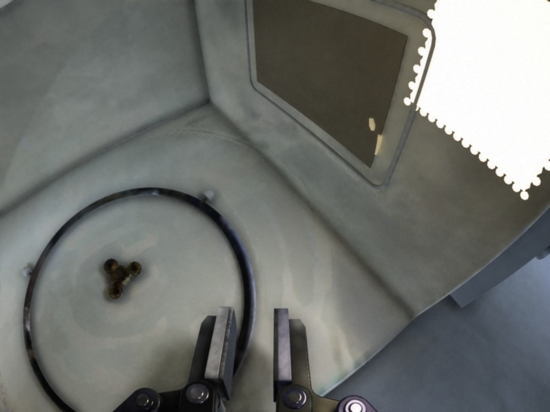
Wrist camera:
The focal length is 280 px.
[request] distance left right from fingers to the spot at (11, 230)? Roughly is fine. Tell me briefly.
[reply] Best guess: 24 centimetres left.
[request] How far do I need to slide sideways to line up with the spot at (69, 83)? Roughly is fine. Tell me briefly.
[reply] My estimate is 17 centimetres left.
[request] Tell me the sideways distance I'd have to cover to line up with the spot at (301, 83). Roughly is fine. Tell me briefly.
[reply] Roughly 2 centimetres right.
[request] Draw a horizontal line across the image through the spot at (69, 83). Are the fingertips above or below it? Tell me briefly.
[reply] In the image, the fingertips are below the spot at (69, 83).
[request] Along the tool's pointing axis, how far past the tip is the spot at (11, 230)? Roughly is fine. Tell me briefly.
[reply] Approximately 7 centimetres.
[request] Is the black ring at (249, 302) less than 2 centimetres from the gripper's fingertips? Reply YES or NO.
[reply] NO
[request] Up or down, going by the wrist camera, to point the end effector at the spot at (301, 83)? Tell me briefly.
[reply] I'd say up.
